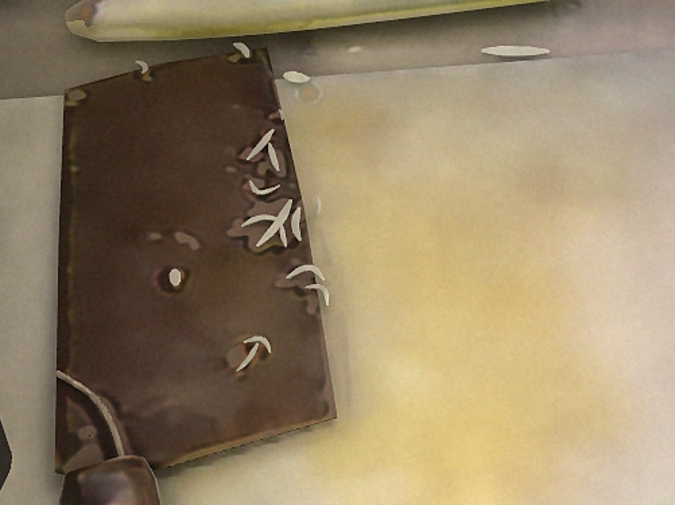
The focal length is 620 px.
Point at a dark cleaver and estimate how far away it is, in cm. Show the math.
Position in the image: (194, 302)
Edge pixels: (56, 344), (325, 344)
Span in pixels = 325 - 56 = 269 px
Real span ~ 11.5 cm
Distance = focal length * real span / span in pixels = 620 * 11.5 / 269 = 26.5 cm
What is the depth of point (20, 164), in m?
0.304
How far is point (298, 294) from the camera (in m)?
0.279
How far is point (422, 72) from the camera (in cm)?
32.5
